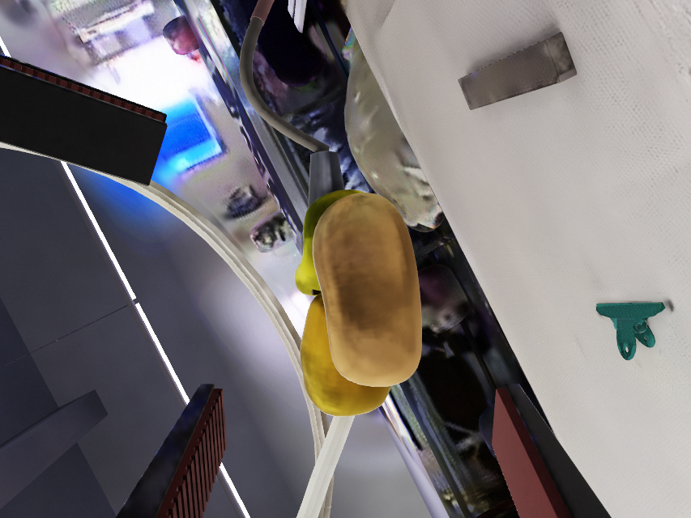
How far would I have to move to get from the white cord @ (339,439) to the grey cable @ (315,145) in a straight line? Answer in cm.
Between the white cord @ (339,439) and the grey cable @ (315,145), the distance is 13.2 centimeters.
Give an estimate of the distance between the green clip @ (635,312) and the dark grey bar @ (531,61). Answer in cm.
A string stretched from the green clip @ (635,312) to the dark grey bar @ (531,61) would measure 32.2 centimeters.
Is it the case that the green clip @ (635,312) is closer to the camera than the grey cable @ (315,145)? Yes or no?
No.
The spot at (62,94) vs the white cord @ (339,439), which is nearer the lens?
Out of the spot at (62,94) and the white cord @ (339,439), closest to the camera is the spot at (62,94).
